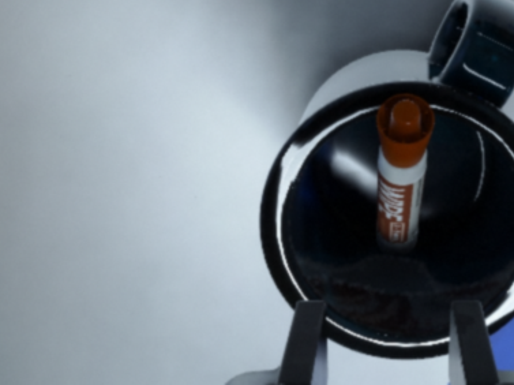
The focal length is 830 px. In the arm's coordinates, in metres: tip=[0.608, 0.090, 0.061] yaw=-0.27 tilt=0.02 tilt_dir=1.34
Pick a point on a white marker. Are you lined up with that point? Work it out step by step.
White marker: at (402, 195)
Going straight down, the gripper lands at: (386, 191)
Error right in the image ≈ 0.005 m
Error up in the image ≈ -0.001 m
Image right, in the arm's axes = (cos(yaw), sin(yaw)) = (cos(-0.27), sin(-0.27)) = (0.964, -0.267)
Image up, in the arm's axes = (-sin(yaw), cos(yaw)) = (0.267, 0.964)
Move = error right * image right + error up * image up = 0.005 * (0.964, -0.267) + (-0.001) * (0.267, 0.964) = (0.005, -0.002) m
New position = tip + move = (0.608, 0.090) + (0.005, -0.002) = (0.613, 0.088) m
Distance to move = sqrt(0.005^2 + (-0.002)^2) = 0.005 m
Lined up (within 0.02 m)? 0.005 < 0.02, so yes
